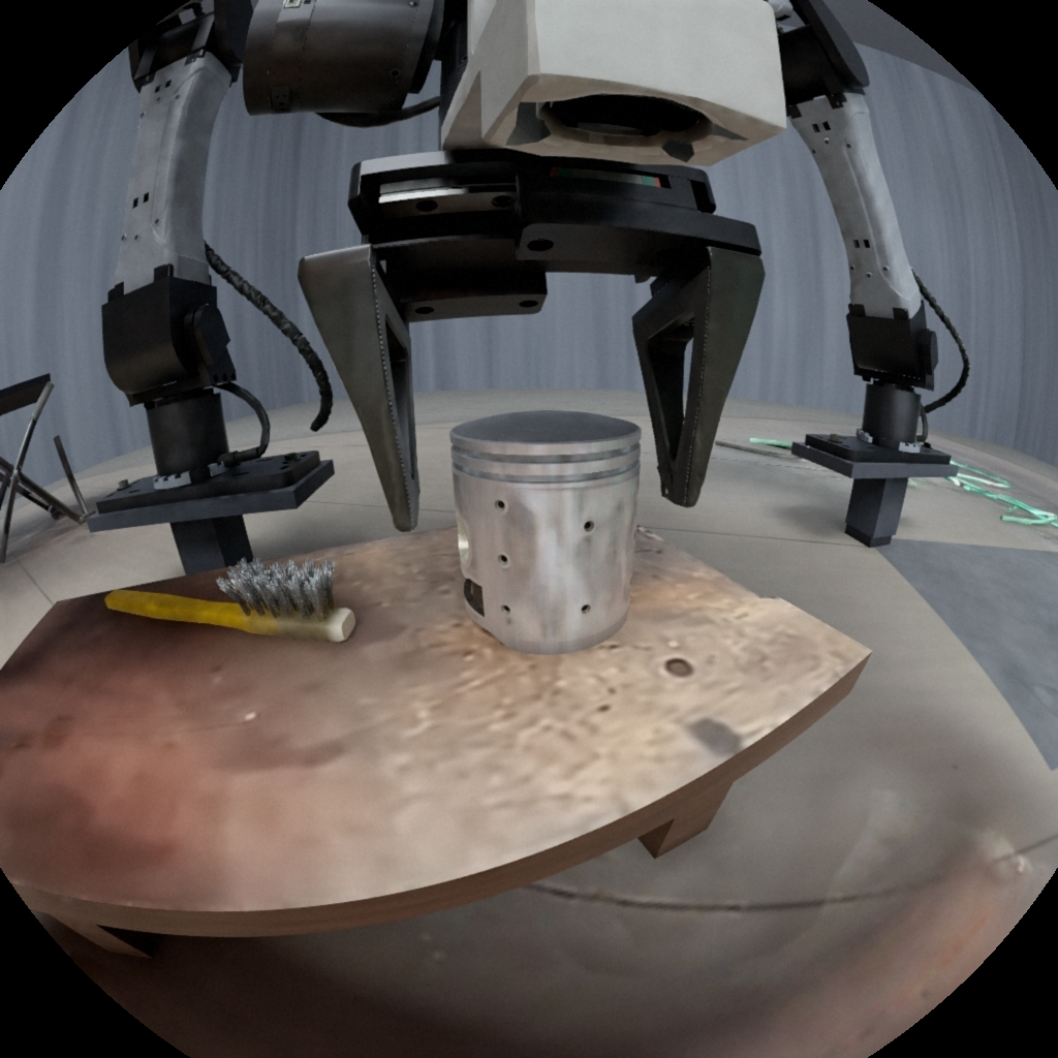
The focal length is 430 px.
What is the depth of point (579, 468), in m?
0.098
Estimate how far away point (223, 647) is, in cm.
11.5
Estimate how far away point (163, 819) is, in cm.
5.5
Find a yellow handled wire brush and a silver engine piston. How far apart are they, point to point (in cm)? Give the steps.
Yellow handled wire brush: pixel (303, 596), depth ≈ 11.9 cm
Silver engine piston: pixel (525, 479), depth ≈ 10.0 cm
Gap in the image plane ≈ 7.5 cm
Depth gap = 11.9 - 10.0 = 1.9 cm
Total distance = sqrt(gap in the image plane^2 + depth gap^2) = sqrt(7.5^2 + 1.9^2) = 7.7 cm
